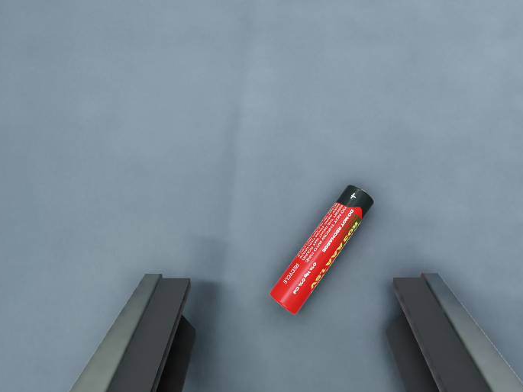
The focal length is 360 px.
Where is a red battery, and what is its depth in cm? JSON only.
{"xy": [351, 209], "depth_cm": 11.3}
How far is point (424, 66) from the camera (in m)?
0.137
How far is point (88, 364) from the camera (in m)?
0.068
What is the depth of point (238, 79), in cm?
14.6
